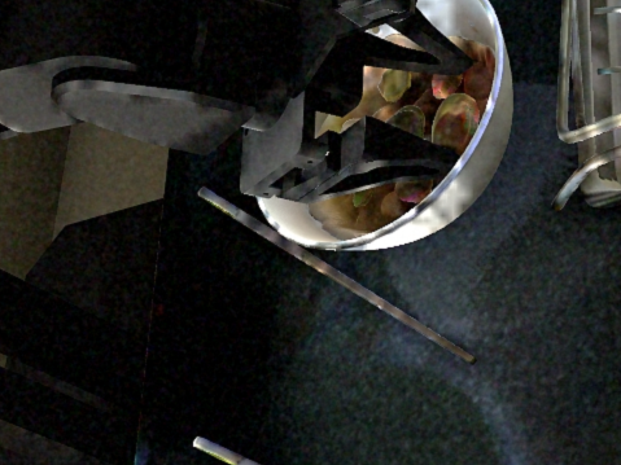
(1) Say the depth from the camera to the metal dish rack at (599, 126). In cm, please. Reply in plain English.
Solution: About 57.5 centimeters.
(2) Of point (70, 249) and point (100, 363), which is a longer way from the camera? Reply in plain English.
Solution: Probably point (70, 249).
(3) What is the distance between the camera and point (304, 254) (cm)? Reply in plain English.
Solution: It's 74.9 centimeters away.
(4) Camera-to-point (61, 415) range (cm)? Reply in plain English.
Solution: About 140.8 centimeters.
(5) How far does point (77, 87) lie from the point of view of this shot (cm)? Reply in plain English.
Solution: Estimated at 56.7 centimeters.
